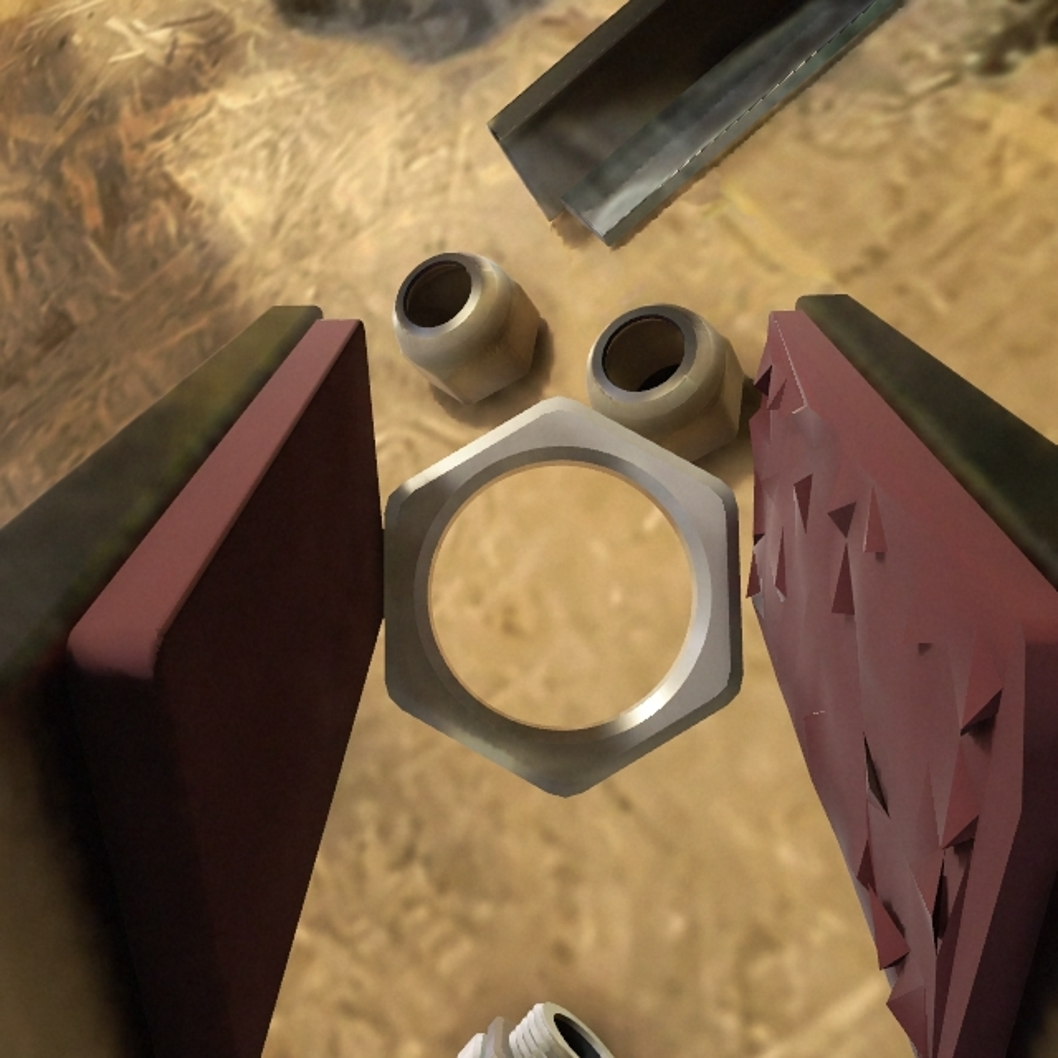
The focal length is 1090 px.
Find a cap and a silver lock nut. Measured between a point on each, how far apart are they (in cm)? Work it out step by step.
Cap: pixel (693, 392), depth ≈ 21.0 cm
Silver lock nut: pixel (433, 511), depth ≈ 7.8 cm
Gap across the image ≈ 4.6 cm
Depth gap = 21.0 − 7.8 = 13.2 cm
Total distance = √(gap across the image² + depth gap²) = √(4.6² + 13.2²) = 14.0 cm
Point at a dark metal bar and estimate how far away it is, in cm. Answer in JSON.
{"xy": [748, 57], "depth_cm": 25.5}
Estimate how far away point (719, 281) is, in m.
0.242
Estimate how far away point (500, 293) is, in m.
0.240
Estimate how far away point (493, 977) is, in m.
0.207
